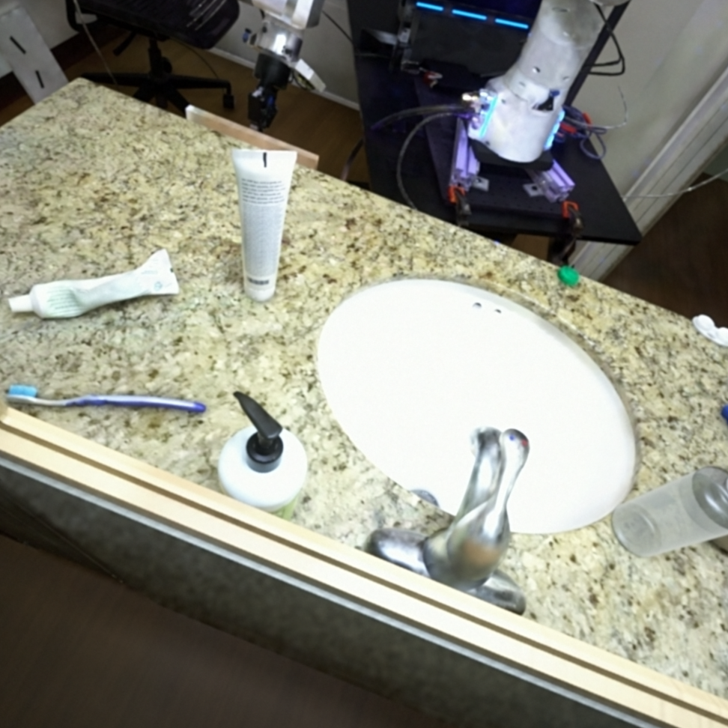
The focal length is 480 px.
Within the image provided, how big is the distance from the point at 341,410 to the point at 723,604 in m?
0.477

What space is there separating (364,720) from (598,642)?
2.753ft

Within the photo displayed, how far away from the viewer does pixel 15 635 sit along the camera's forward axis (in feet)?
3.357

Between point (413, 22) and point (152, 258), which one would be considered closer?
point (152, 258)

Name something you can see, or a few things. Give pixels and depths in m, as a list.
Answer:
- chrome faucet (488,550): 0.385 m
- white toothpaste tube (78,292): 0.515 m
- white rectangular panel (11,44): 1.761 m
- clear bottle (664,524): 0.459 m

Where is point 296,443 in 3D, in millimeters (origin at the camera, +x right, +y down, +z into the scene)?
(-53, 61, 374)

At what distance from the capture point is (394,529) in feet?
1.530

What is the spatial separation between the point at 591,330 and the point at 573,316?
0.031 m

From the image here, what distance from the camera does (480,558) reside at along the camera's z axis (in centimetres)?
38.7

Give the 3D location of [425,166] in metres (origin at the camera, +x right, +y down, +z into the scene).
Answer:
(0.129, -0.416, 1.013)

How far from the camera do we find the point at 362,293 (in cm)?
68.7

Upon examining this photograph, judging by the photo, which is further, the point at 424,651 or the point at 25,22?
the point at 25,22

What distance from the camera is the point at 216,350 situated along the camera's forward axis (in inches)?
21.31

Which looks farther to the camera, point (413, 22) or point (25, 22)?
point (25, 22)

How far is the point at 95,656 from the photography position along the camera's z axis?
103.3 centimetres

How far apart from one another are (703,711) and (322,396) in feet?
1.301

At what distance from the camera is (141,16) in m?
1.566

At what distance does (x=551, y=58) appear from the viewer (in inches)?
32.34
